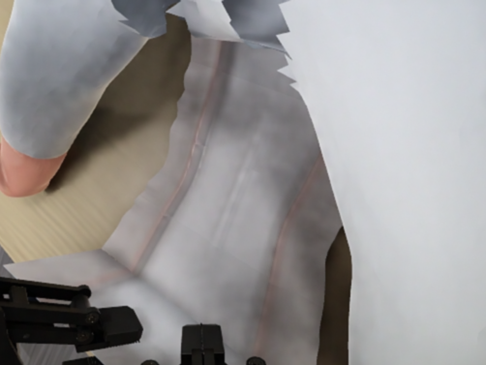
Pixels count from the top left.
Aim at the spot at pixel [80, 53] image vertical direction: up
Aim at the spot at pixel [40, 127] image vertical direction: up
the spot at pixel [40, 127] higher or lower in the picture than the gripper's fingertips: higher
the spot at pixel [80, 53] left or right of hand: left
